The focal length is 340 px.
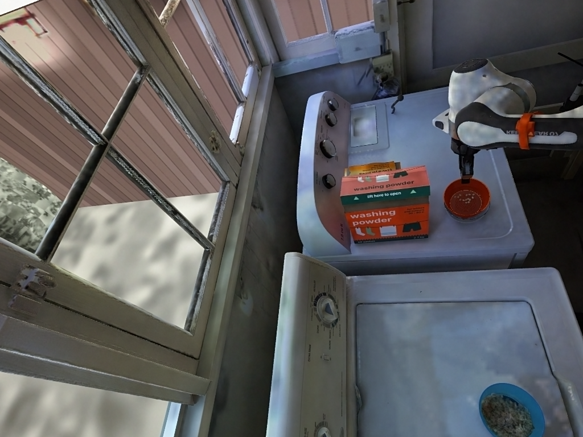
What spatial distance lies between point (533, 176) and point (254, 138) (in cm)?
169.4

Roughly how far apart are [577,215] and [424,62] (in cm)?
121.2

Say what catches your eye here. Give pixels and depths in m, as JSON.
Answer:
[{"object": "large washer dial", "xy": [325, 304], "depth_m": 0.890}, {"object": "blue bowl", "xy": [537, 416], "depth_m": 0.713}, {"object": "oats", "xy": [501, 432], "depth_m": 0.720}, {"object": "orange bowl", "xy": [459, 194], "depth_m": 1.023}, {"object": "orange detergent box", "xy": [375, 201], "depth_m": 0.891}]

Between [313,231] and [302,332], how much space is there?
1.053ft

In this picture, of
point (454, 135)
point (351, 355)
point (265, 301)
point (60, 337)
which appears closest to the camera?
point (60, 337)

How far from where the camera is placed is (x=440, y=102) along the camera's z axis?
1.314 m

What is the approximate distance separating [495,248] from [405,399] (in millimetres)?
480

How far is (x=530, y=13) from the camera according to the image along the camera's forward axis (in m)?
1.260

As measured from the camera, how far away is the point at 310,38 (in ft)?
4.584

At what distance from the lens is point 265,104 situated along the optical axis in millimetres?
1370

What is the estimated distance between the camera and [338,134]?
4.286 feet

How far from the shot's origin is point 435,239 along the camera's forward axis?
102.0 cm

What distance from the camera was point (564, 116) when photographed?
59.1 centimetres

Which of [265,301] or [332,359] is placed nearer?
[332,359]

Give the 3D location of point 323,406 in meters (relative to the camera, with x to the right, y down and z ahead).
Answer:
(0.073, 0.432, 0.783)

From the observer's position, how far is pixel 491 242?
0.964 meters

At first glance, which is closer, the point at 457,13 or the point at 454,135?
the point at 454,135

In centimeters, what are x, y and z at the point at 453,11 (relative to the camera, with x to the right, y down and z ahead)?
(60.7, -77.6, 127.8)
